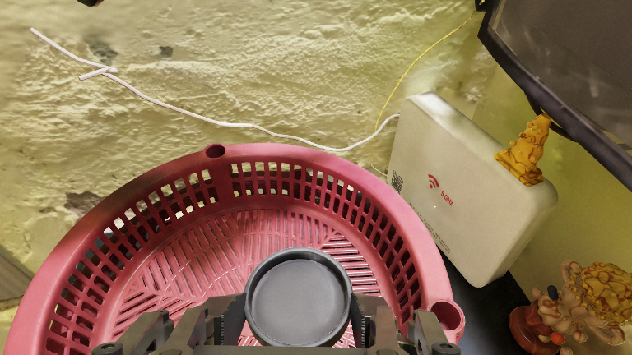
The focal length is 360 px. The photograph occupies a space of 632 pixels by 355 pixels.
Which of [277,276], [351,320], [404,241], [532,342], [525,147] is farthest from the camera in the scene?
[532,342]

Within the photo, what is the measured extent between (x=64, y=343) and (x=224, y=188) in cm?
18.0

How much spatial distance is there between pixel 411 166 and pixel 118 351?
1.456 ft

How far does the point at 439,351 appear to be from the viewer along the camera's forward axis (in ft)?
0.26

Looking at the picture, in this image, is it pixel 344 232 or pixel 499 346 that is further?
pixel 499 346

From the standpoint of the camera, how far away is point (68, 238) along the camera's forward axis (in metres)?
0.29

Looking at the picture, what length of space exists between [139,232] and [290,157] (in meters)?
0.16

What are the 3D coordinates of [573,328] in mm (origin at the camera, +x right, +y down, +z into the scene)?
(250, 147, 347)

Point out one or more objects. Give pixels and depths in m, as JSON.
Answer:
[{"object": "white cable", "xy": [112, 70], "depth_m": 0.299}, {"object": "black round cap", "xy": [318, 294], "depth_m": 0.188}, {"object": "small gold figurine", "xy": [520, 162], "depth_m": 0.336}, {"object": "ornate figurine", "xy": [611, 284], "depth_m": 0.292}, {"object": "white router box", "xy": [483, 203], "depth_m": 0.382}, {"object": "pink plastic basket", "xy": [228, 265], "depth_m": 0.340}]

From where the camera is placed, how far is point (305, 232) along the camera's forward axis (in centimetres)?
36.7

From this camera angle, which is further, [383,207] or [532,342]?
[532,342]

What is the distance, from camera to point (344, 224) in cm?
36.8

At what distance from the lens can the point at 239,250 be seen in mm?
352

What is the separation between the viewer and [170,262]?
0.34 metres

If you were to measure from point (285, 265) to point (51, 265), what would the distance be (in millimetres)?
196

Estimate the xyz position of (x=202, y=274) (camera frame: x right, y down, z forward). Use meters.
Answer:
(-0.107, 0.091, 0.335)

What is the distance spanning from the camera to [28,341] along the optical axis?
231 millimetres

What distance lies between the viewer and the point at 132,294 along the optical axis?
319 mm
